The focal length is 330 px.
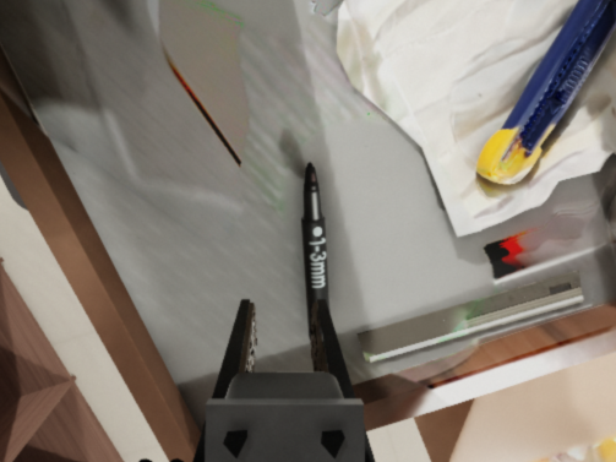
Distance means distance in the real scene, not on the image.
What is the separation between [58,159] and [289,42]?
158 millimetres

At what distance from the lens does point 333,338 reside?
137 mm

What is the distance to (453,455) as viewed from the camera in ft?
2.084

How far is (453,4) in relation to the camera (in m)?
0.187

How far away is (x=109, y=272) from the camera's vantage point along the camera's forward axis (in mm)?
210

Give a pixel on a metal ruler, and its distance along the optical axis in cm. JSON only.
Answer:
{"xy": [397, 341], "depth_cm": 25.7}

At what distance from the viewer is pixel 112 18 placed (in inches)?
6.84

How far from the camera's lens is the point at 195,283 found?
0.227 meters

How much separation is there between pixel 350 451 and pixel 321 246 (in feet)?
0.511

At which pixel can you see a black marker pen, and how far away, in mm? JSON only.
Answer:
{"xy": [315, 227], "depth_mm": 208}

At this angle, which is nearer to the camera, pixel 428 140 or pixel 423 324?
pixel 428 140

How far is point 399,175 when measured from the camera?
221mm

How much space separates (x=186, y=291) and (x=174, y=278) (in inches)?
0.47

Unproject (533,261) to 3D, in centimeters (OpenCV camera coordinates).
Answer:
(15.8, 2.0, 25.1)

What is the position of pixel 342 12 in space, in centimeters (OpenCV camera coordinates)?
(1.9, -12.5, 18.5)

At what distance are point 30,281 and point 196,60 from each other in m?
1.457

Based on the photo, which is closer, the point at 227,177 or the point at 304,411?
the point at 304,411

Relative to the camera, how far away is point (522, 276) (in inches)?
10.00

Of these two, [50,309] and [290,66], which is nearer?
[290,66]
